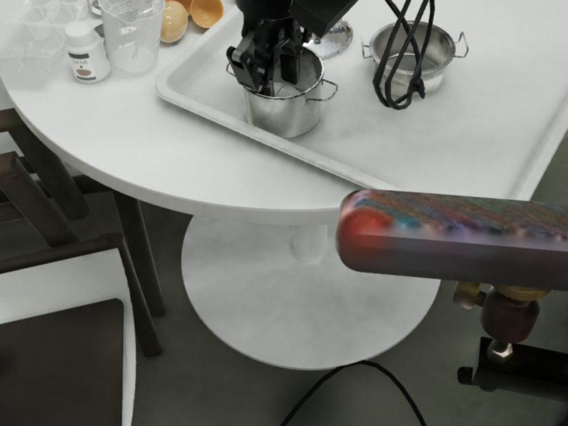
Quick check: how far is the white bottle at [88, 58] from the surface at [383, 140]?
roughly 1.2 ft
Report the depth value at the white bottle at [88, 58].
Roughly 2.8 ft from the viewpoint.
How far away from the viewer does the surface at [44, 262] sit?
Around 3.6 ft.
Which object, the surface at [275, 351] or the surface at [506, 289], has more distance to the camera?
The surface at [275, 351] sits farther back.
